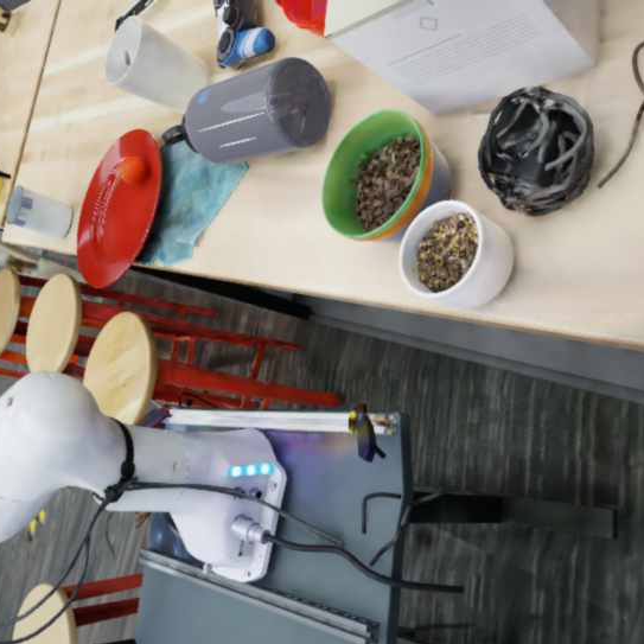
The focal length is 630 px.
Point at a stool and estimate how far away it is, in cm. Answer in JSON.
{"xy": [120, 389], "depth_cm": 158.3}
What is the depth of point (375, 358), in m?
1.897
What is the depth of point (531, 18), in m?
0.452
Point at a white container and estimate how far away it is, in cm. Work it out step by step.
Pixel: (467, 292)
Edge pixels: (405, 231), (506, 281)
Span in pixels = sqrt((506 - 405)^2 + (281 - 231)^2) = 113 px
Actual span ≈ 9.3 cm
Depth = focal length * actual span / span in pixels = 630 * 9.3 / 113 = 51.8 cm
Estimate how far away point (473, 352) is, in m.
1.670
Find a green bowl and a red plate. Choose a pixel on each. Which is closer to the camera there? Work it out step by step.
Green bowl: at (335, 180), depth ≈ 61.2 cm
Red plate: at (102, 248), depth ≈ 104.0 cm
Compare the depths: 61.2 < 104.0
Closer to the camera: green bowl
